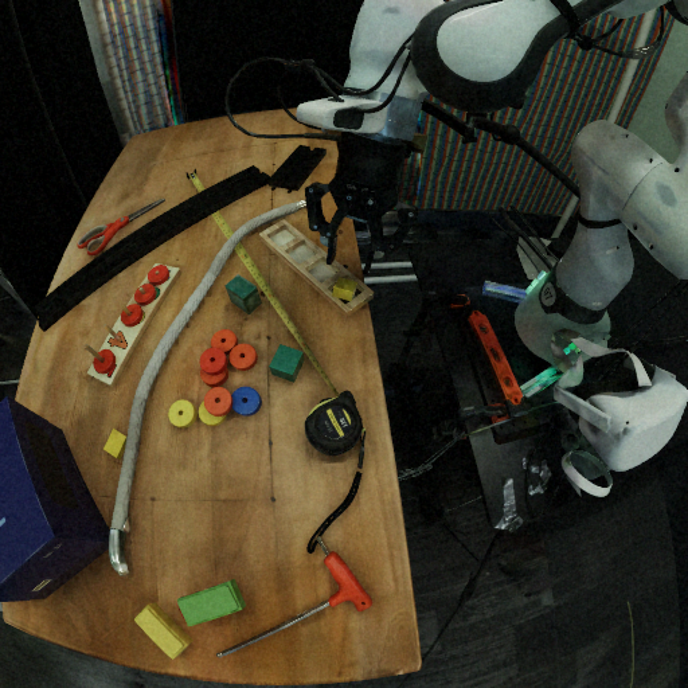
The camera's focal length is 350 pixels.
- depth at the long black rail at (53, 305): 47.5 cm
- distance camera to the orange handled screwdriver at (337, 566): 32.0 cm
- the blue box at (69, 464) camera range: 34.6 cm
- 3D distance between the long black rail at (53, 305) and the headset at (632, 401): 91.4 cm
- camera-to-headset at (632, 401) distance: 35.7 cm
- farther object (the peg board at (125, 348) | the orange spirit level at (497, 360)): the orange spirit level
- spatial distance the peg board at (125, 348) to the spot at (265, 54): 92.9 cm
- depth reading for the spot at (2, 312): 77.8 cm
